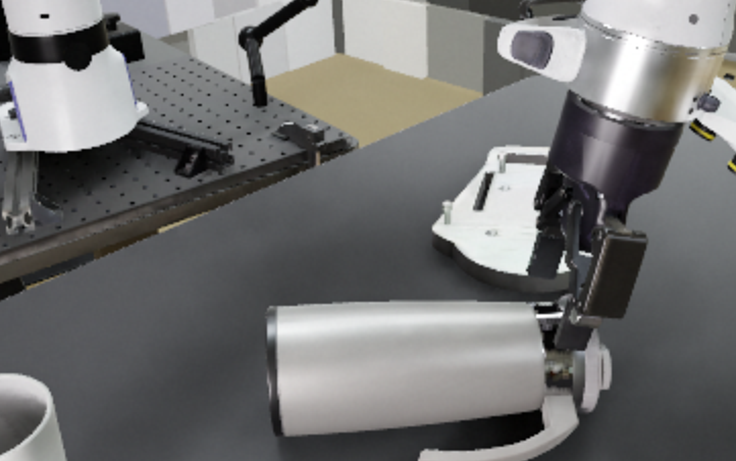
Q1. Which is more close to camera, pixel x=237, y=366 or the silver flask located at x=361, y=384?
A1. the silver flask located at x=361, y=384

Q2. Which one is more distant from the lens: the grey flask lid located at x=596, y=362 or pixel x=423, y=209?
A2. pixel x=423, y=209

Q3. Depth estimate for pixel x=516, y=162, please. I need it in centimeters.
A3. 103.1cm

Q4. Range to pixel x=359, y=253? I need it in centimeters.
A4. 88.3cm

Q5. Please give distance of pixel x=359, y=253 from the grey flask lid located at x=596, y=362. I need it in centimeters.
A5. 32.5cm

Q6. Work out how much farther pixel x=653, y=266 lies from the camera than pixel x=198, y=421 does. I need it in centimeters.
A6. 16.6cm

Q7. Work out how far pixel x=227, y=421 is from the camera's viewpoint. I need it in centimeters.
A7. 67.1cm

